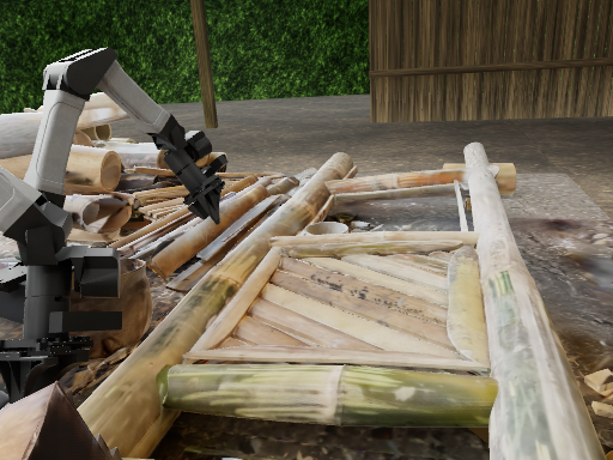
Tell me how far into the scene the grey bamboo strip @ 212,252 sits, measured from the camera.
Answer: About 1133 millimeters from the camera.
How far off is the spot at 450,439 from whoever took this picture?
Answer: I'd estimate 596 millimeters.
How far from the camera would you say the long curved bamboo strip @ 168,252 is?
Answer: I'd say 1059 millimeters.
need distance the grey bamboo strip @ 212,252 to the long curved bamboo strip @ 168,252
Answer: Estimated: 110 millimeters.
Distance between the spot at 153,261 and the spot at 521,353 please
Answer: The distance is about 752 millimeters.
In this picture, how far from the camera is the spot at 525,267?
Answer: It's 754 millimeters away.
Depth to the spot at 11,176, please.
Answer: Approximately 645 millimeters.
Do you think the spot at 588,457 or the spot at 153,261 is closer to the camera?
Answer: Looks like the spot at 588,457.
